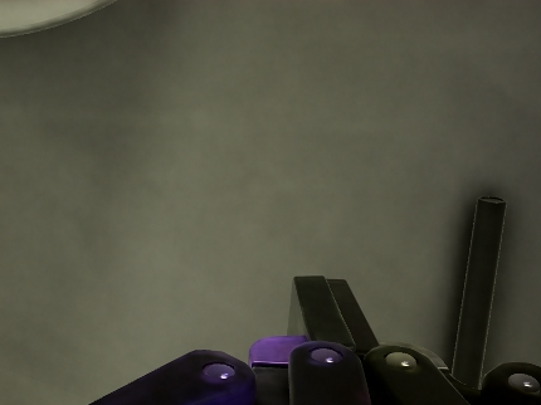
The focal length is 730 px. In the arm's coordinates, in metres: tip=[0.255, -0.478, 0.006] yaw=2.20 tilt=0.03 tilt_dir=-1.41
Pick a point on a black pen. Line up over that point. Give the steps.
Black pen: at (479, 250)
Spot straight below the gripper: (278, 202)
Error right in the picture ≈ 0.069 m
Error up in the picture ≈ -0.012 m
Picture right, in the arm's axes = (cos(yaw), sin(yaw)) = (cos(2.20), sin(2.20)) = (-0.589, 0.808)
Picture up, in the arm's axes = (-sin(yaw), cos(yaw)) = (-0.808, -0.589)
Move = error right · picture right + error up · picture up = 0.069 · (-0.589, 0.808) + (-0.012) · (-0.808, -0.589) = (-0.031, 0.063) m
Target = tip + move = (0.255, -0.478) + (-0.031, 0.063) = (0.224, -0.415) m
Length of the move = √((-0.031)² + 0.063²) = 0.070 m
Lined up before moving (within 0.02 m)? 0.070 ≥ 0.02, so no
